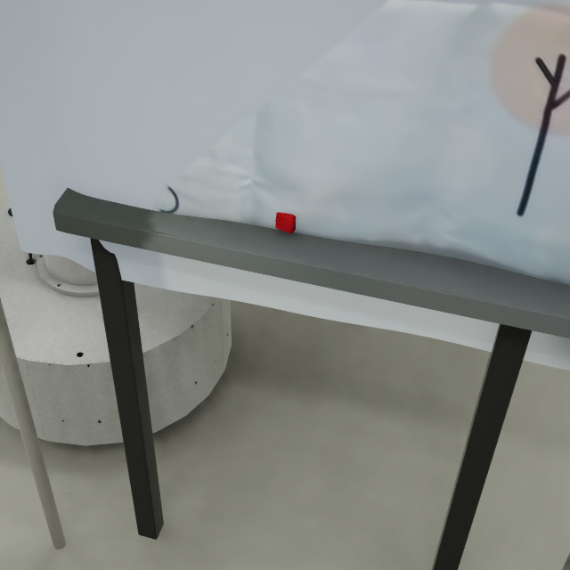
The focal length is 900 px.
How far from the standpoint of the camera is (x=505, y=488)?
1.66m

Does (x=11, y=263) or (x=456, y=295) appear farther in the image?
(x=11, y=263)

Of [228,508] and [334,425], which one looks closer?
[228,508]

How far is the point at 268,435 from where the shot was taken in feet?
5.68

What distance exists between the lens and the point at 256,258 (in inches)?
38.99

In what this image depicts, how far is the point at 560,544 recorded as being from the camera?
1.58m

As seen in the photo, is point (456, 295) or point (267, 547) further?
point (267, 547)

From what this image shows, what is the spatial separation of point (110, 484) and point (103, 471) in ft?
0.10

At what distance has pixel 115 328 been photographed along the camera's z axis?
1.20 meters

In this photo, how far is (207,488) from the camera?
64.70 inches

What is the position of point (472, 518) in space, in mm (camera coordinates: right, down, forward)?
(264, 329, 1265)

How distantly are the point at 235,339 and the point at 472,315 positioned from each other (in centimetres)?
100.5

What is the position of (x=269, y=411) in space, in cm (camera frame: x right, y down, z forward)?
(-3.1, 25.0, 177.5)

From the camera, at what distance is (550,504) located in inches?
64.46

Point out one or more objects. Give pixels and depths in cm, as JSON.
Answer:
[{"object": "red charger plug", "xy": [285, 220], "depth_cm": 100.1}]

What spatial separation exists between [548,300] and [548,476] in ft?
2.76

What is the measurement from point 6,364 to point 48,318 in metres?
0.34

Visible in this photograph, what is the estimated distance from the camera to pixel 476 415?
1119 millimetres
